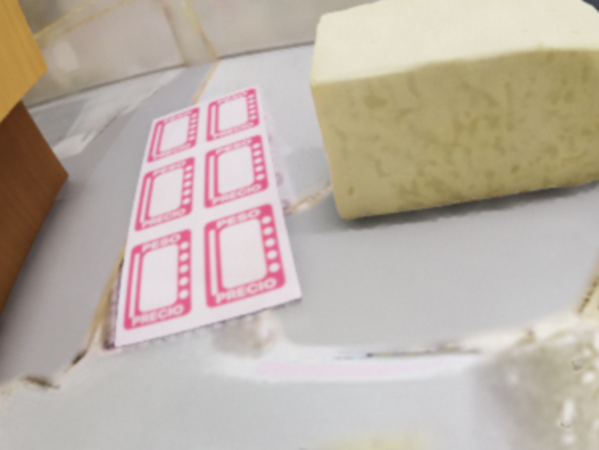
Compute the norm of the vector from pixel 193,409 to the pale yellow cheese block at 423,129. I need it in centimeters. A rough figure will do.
12 cm

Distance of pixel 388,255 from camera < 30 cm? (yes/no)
yes

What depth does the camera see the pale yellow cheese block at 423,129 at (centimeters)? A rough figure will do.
13 cm

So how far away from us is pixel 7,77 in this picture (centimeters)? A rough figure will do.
16 cm

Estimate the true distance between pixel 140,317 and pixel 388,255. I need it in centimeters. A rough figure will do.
10 cm

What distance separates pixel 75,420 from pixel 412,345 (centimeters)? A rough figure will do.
13 cm

